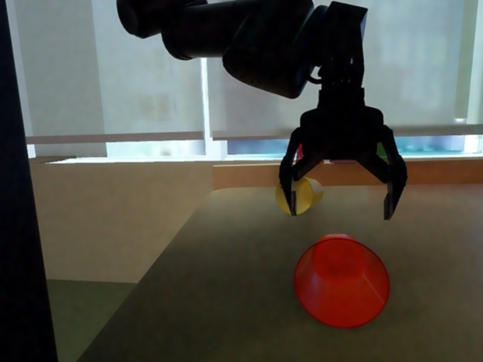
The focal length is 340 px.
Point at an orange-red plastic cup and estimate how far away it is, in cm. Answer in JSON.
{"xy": [336, 268], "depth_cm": 36.5}
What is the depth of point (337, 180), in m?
0.909
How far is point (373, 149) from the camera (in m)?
0.383
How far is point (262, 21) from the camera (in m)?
0.402
